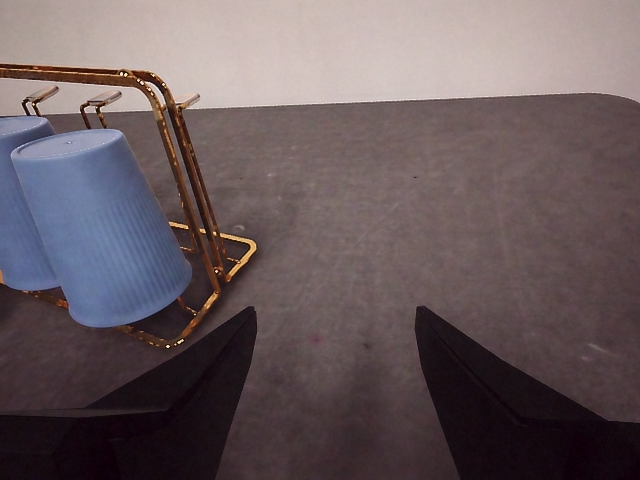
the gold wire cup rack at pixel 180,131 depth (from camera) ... 22.2 cm
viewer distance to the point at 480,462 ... 8.1 cm
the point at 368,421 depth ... 21.0 cm
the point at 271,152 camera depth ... 52.1 cm
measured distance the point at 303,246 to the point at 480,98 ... 49.7 cm
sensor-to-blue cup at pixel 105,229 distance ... 20.0 cm
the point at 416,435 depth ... 20.2 cm
